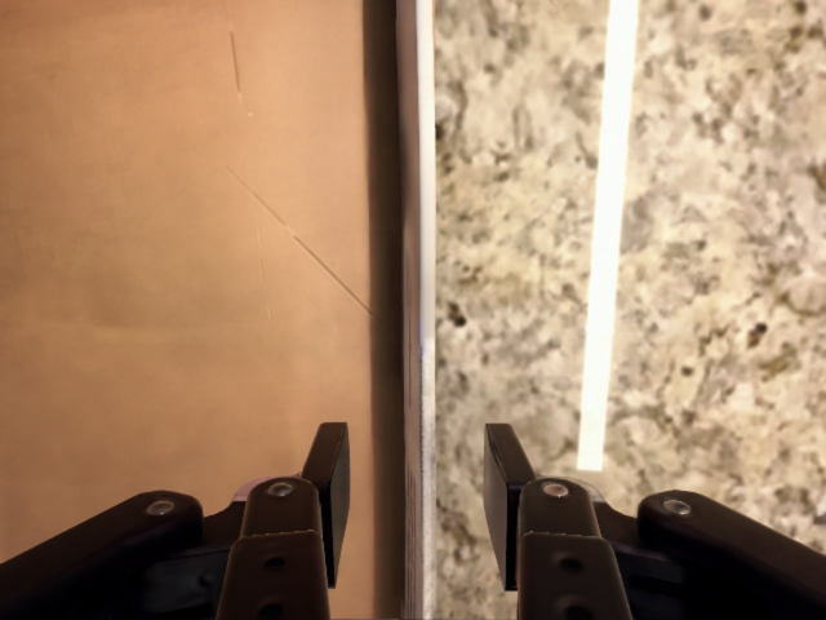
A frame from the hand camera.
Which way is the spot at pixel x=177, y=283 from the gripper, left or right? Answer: left
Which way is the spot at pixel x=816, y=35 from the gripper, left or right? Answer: right
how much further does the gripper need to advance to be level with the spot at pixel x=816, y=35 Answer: 0.053 metres
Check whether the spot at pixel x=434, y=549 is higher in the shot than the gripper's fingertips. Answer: no
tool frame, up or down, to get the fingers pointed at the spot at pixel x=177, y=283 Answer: up
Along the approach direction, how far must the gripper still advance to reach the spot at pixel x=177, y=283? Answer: 0.051 metres
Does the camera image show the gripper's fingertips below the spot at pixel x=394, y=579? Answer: no
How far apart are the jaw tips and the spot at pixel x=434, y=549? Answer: 0.036 metres
